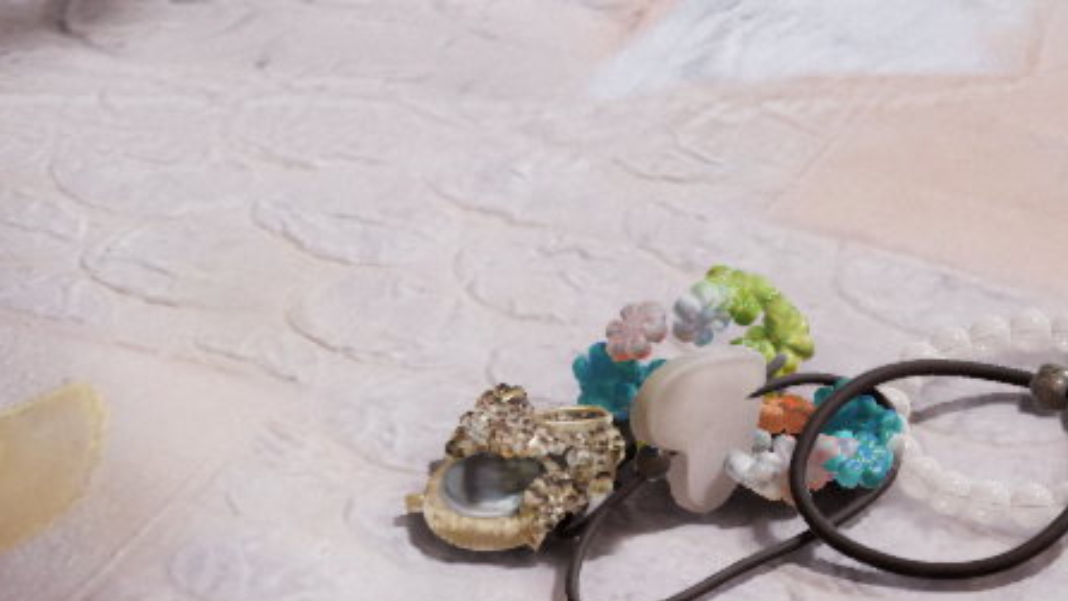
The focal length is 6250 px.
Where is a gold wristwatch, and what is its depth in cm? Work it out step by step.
Location: (516, 470)
Edges: (470, 548), (570, 404)
Apparent span = √((570 − 470)² + (548 − 404)²) = 175 px
Real span ≈ 3.4 cm
Depth = focal length × real span ÷ apparent span = 6250 × 3.4 ÷ 175 = 121.4 cm
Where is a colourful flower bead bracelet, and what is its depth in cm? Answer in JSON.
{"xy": [714, 298], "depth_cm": 117.7}
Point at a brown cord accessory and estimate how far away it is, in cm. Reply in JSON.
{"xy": [683, 405], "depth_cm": 115.5}
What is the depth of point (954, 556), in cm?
115.2
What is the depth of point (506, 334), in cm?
122.3
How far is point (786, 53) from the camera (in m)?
1.29
